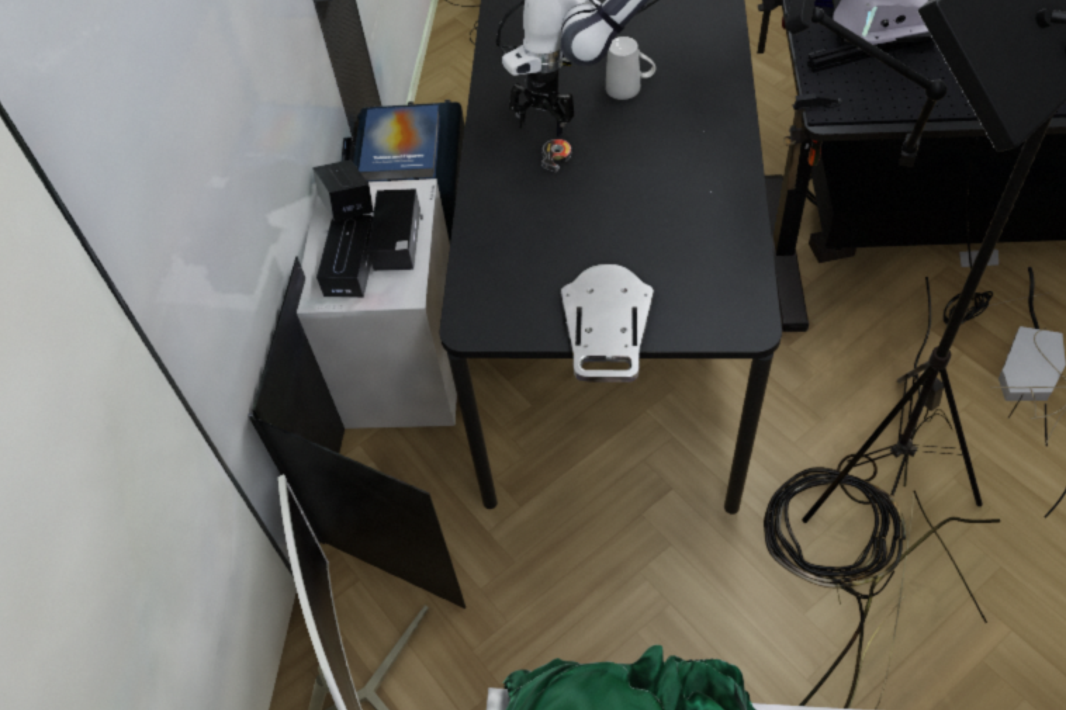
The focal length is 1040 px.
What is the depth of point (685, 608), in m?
2.526
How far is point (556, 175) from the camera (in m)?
2.392
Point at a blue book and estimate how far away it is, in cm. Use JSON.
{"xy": [407, 155], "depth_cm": 282.0}
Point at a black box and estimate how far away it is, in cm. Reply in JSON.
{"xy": [398, 208], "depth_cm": 255.9}
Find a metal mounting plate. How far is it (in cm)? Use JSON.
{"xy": [616, 284], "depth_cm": 216.0}
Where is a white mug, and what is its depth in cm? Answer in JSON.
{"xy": [623, 55], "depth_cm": 241.8}
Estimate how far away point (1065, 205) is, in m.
2.790
